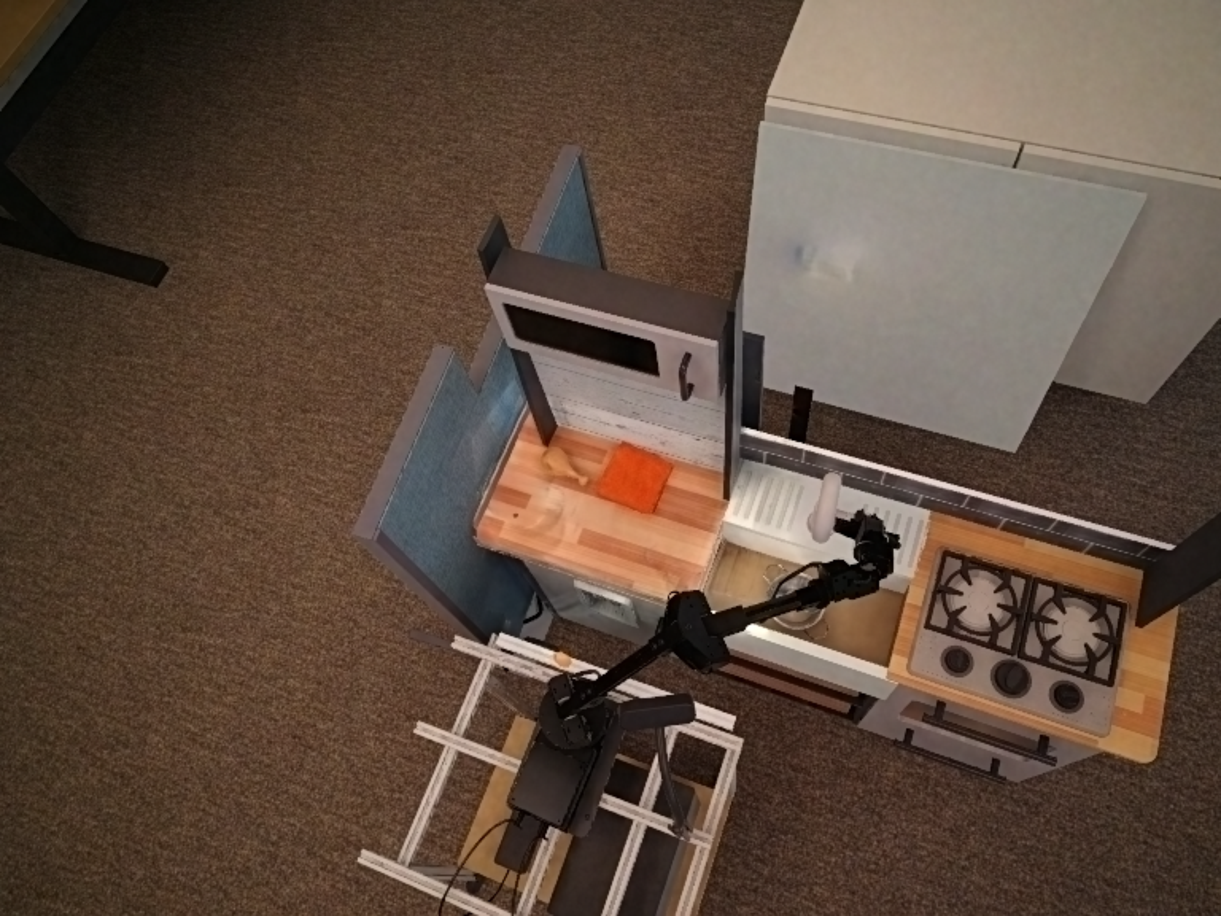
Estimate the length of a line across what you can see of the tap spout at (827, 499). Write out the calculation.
True span ≈ 10.5 cm
Opposite edges: (818, 543), (834, 472)
Apparent span = √((834 - 818)² + (543 - 472)²) = 73 px
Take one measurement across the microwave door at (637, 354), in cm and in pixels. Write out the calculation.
True span ≈ 31.9 cm
Opposite edges: (496, 318), (718, 375)
Apparent span = √((718 - 496)² + (375 - 318)²) = 229 px
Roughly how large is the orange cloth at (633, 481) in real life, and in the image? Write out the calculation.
True span ≈ 10.7 cm
Opposite edges: (623, 505), (647, 450)
Apparent span = √((647 - 623)² + (505 - 450)²) = 60 px
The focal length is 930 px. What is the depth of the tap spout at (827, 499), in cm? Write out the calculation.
Distance from the camera = focal length · true span / apparent span = 930 · 10.5 / 73 = 133.8 cm
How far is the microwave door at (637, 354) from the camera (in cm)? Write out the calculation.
Distance from the camera = focal length · true span / apparent span = 930 · 31.9 / 229 = 129.6 cm
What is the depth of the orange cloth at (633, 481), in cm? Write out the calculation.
Distance from the camera = focal length · true span / apparent span = 930 · 10.7 / 60 = 165.8 cm
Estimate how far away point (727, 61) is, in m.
2.70
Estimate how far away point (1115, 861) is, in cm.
174.6
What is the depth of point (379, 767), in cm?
198.3
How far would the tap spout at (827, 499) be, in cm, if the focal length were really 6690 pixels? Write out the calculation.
Distance from the camera = focal length · true span / apparent span = 6690 · 10.5 / 73 = 962.3 cm
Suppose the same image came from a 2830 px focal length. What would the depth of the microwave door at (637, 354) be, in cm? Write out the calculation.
Distance from the camera = focal length · true span / apparent span = 2830 · 31.9 / 229 = 394.2 cm
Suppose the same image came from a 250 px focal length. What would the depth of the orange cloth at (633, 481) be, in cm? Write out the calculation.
Distance from the camera = focal length · true span / apparent span = 250 · 10.7 / 60 = 44.6 cm
